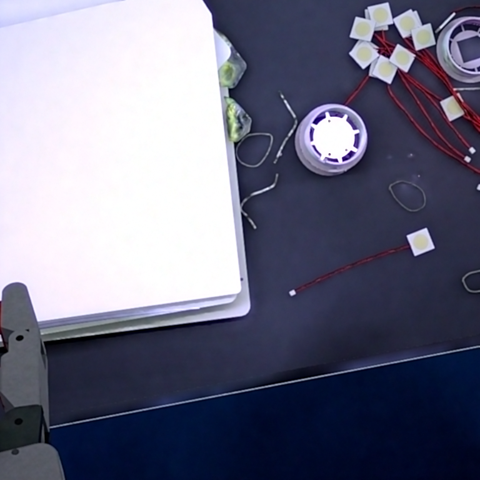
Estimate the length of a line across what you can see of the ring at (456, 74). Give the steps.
Real size ≈ 5.4 cm
Edges: (458, 18), (458, 80)
Apparent size = 80 − 18 = 62 px
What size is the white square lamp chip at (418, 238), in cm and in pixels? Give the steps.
Real size ≈ 1.8 cm
Edges: (416, 231), (424, 251)
Apparent size = √((424 − 416)² + (251 − 231)²) = 22 px
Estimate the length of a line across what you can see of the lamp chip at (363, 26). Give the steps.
Real size ≈ 1.9 cm
Edges: (360, 39), (365, 18)
Apparent size = √((365 − 360)² + (39 − 18)²) = 22 px
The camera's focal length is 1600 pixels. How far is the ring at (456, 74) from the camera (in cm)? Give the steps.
Distance = focal length × real size / apparent size = 1600 × 5.4 / 62 = 139.4 cm
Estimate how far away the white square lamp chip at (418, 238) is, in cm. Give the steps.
Distance = focal length × real size / apparent size = 1600 × 1.8 / 22 = 130.9 cm
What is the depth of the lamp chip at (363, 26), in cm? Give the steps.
Distance = focal length × real size / apparent size = 1600 × 1.9 / 22 = 138.2 cm
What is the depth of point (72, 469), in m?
2.08
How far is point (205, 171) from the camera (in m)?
1.32
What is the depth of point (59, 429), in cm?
207.9
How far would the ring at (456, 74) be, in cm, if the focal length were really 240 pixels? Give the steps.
Distance = focal length × real size / apparent size = 240 × 5.4 / 62 = 20.9 cm
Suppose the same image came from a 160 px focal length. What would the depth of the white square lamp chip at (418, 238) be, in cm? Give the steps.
Distance = focal length × real size / apparent size = 160 × 1.8 / 22 = 13.1 cm
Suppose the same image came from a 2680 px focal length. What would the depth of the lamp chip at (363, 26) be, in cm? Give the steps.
Distance = focal length × real size / apparent size = 2680 × 1.9 / 22 = 231.5 cm
